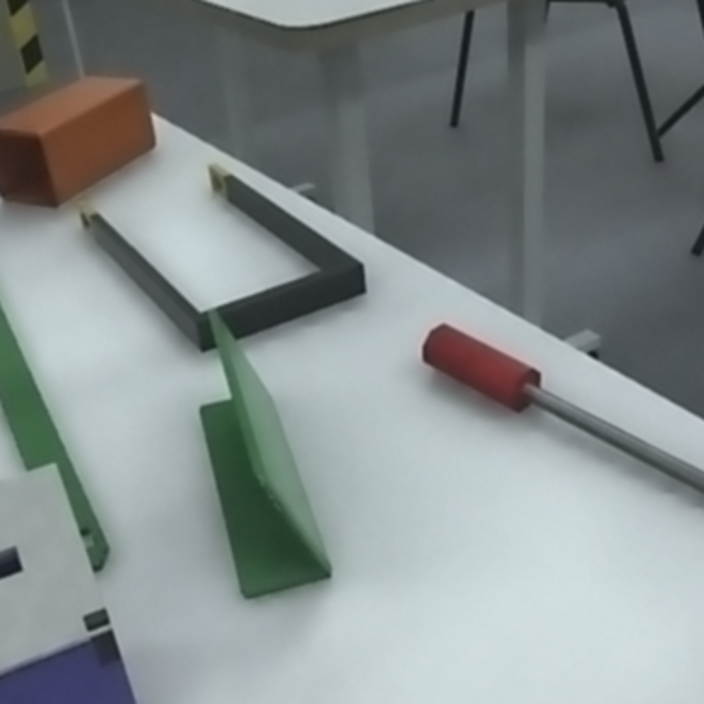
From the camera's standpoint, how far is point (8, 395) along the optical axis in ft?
1.235

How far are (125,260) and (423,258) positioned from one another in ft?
5.659

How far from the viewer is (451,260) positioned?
7.010ft

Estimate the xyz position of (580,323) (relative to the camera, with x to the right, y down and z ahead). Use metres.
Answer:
(0.430, -0.054, 1.878)

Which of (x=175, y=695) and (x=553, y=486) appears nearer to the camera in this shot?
(x=175, y=695)

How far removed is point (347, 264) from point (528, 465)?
0.451ft

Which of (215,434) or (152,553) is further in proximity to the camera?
(215,434)

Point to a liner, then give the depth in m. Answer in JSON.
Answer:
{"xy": [82, 152], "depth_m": 0.543}

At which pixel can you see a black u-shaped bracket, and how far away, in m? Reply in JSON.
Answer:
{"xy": [321, 295], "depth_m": 0.415}

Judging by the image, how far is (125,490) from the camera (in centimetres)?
32.9

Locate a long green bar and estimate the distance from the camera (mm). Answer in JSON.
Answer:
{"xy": [36, 421], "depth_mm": 360}

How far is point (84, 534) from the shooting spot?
310 millimetres

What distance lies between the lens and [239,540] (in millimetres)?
298

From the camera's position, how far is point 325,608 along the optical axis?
0.907 feet

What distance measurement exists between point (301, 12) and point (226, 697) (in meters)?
0.960

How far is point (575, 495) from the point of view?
12.04 inches

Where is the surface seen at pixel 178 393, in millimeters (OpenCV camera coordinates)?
(-64, 16, 375)

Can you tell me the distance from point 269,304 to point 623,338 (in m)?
1.514

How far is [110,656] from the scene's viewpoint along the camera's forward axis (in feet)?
0.720

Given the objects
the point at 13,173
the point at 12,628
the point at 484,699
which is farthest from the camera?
the point at 13,173
